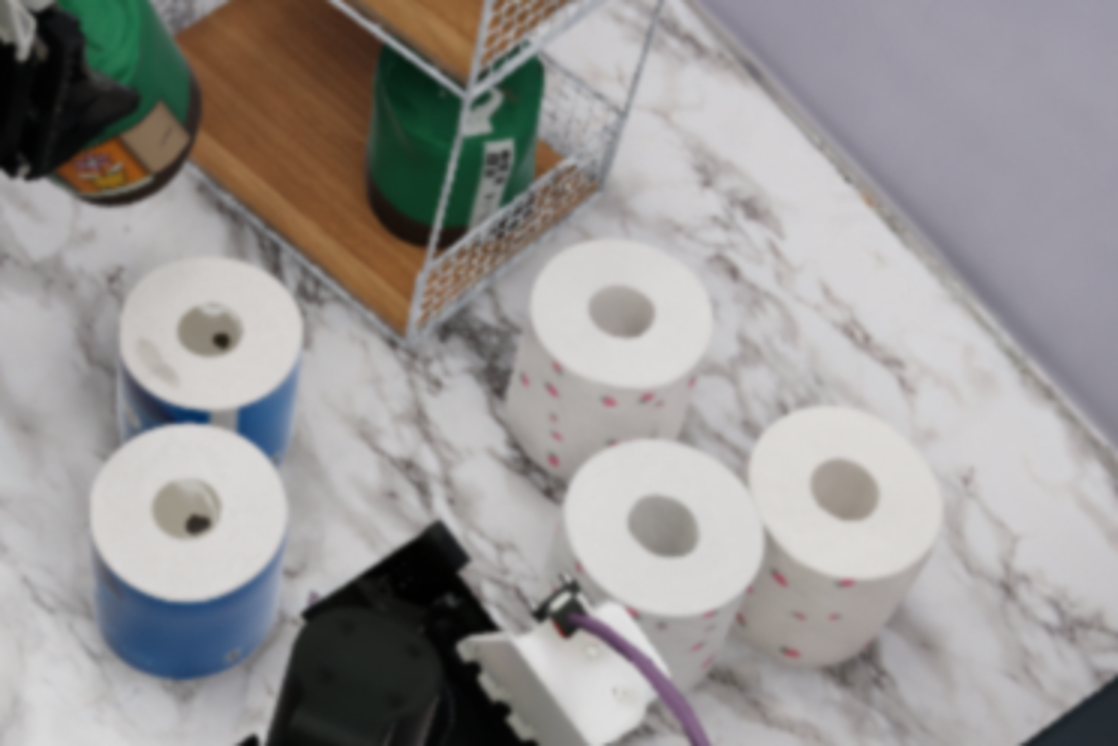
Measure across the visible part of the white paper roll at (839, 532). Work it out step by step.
Actual size ~ 15.3 cm
Edges: (831, 664), (847, 409)
Size in the image = sqrt((847 - 831)**2 + (664 - 409)**2) = 256 px
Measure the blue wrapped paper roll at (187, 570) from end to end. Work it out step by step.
Actual size ~ 14.6 cm
Edges: (187, 424), (187, 679)
Size in the image = 679 - 424 = 255 px
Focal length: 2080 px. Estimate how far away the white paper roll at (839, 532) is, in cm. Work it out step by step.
Distance = focal length * actual size / size in the image = 2080 * 15.3 / 256 = 124.3 cm
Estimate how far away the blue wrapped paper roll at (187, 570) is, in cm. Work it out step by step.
Distance = focal length * actual size / size in the image = 2080 * 14.6 / 255 = 119.1 cm
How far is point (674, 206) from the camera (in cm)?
144.2
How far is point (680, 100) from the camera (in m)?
1.500
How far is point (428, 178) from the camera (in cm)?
132.4
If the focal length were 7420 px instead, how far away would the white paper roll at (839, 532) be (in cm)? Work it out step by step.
Distance = focal length * actual size / size in the image = 7420 * 15.3 / 256 = 443.5 cm
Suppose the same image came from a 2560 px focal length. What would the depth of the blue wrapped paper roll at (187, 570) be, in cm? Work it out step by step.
Distance = focal length * actual size / size in the image = 2560 * 14.6 / 255 = 146.6 cm
